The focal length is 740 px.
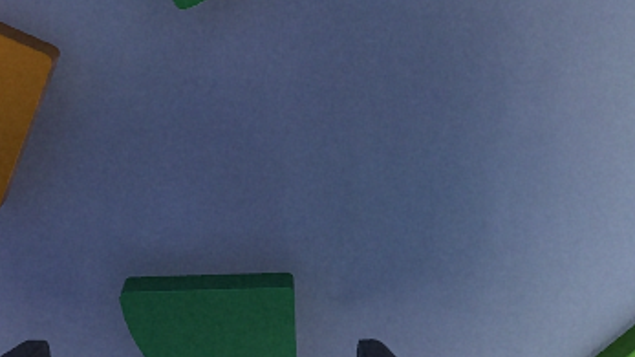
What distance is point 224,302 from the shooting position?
0.110 m

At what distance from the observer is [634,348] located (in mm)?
119

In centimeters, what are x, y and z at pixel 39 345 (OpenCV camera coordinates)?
(-3.6, 2.1, 9.4)

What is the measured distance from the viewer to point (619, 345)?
0.121m

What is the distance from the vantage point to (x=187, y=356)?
11.4cm

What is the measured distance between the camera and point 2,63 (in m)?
0.093

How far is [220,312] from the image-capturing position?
111 mm

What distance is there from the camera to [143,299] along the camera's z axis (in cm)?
10.9

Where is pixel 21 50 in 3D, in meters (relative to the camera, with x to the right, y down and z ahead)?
(-0.038, -0.016, 0.092)

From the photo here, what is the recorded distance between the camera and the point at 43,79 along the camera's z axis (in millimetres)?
94

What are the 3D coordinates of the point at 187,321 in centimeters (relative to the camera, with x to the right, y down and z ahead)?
(-2.0, 2.1, 11.1)

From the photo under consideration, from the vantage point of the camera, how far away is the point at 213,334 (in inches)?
4.43
